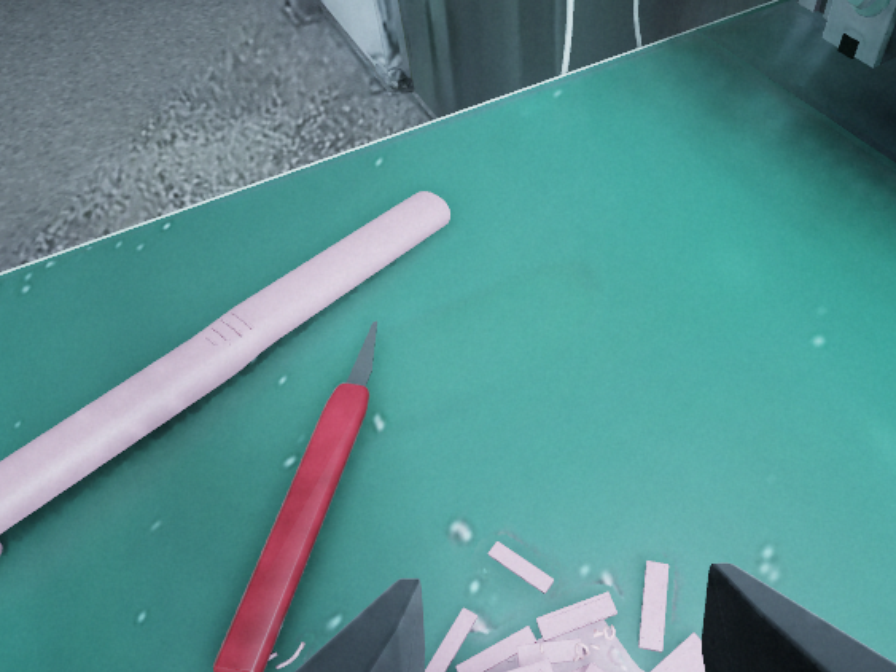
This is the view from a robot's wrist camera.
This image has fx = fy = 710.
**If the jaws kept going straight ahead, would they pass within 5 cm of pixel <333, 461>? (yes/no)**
no

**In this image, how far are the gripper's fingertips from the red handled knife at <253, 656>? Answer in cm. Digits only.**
18.3

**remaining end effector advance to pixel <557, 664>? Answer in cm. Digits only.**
11.1

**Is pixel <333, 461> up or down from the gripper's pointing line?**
down

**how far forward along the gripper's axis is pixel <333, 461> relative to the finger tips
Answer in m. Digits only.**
0.172

